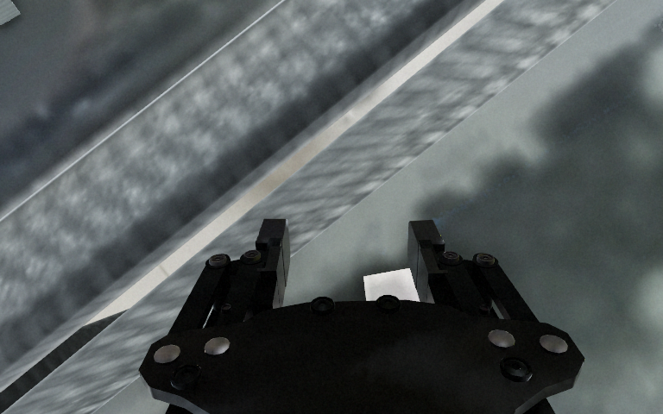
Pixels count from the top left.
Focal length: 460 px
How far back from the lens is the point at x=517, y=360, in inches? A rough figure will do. 4 in
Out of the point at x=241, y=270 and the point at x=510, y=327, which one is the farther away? The point at x=241, y=270
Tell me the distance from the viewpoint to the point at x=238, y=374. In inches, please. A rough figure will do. 4 in
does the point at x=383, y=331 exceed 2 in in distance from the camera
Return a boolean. True
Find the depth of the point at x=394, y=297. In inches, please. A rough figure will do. 4 in
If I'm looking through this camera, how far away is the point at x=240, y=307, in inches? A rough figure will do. 4 in
